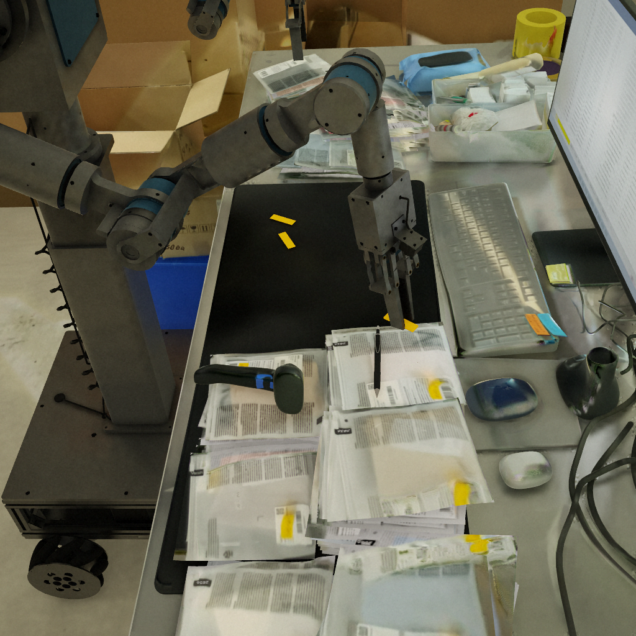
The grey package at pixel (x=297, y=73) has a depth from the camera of one hundred eighty-four centimetres.
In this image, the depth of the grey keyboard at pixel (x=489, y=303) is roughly one hundred twenty-seven centimetres.
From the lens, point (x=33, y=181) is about ninety-five centimetres away.
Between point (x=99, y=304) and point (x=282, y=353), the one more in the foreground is point (x=282, y=353).
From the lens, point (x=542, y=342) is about one hundred nineteen centimetres away.
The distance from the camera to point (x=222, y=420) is one hundred eight centimetres.
